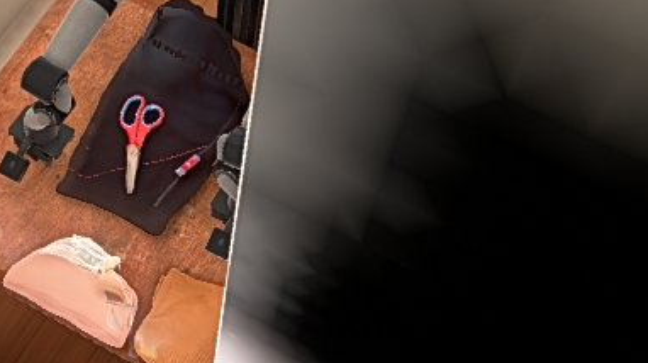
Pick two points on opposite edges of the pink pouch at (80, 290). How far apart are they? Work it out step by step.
Physical span ≈ 21.9 cm
Endpoints: (23, 258), (133, 320)
Apparent span = sqrt((133 - 23)^2 + (320 - 258)^2) = 126 px
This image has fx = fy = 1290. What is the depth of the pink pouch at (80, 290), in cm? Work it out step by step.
Depth = focal length * physical span / apparent span = 1290 * 21.9 / 126 = 224.2 cm
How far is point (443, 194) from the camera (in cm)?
126.1
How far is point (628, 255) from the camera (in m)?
1.18
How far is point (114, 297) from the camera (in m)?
2.11
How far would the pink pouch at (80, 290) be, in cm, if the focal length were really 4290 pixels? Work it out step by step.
Depth = focal length * physical span / apparent span = 4290 * 21.9 / 126 = 745.6 cm
